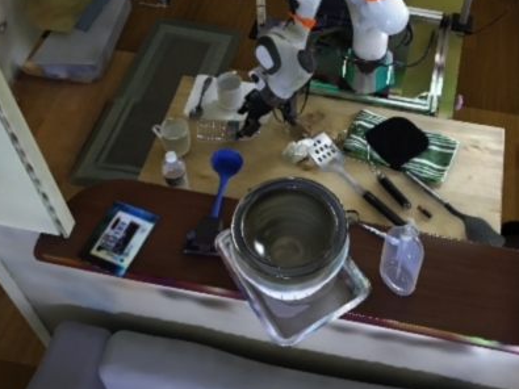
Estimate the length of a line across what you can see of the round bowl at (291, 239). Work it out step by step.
Actual size ≈ 21.4 cm
Opposite edges: (245, 208), (329, 250)
Apparent size = √((329 − 245)² + (250 − 208)²) = 94 px
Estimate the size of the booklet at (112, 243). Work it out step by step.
Actual size ≈ 18.2 cm
Opposite edges: (98, 267), (136, 207)
Apparent size = √((136 − 98)² + (267 − 207)²) = 71 px
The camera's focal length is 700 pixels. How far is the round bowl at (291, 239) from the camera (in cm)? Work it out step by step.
Distance = focal length × actual size ÷ apparent size = 700 × 21.4 ÷ 94 = 159.4 cm
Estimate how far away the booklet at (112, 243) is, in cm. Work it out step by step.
Distance = focal length × actual size ÷ apparent size = 700 × 18.2 ÷ 71 = 179.4 cm
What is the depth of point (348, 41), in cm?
248.8
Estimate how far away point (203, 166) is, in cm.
207.8
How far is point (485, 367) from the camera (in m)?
1.85
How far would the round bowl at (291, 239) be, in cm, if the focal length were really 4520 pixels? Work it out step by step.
Distance = focal length × actual size ÷ apparent size = 4520 × 21.4 ÷ 94 = 1029.0 cm
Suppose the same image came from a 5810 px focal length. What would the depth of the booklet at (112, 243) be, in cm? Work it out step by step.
Distance = focal length × actual size ÷ apparent size = 5810 × 18.2 ÷ 71 = 1489.3 cm
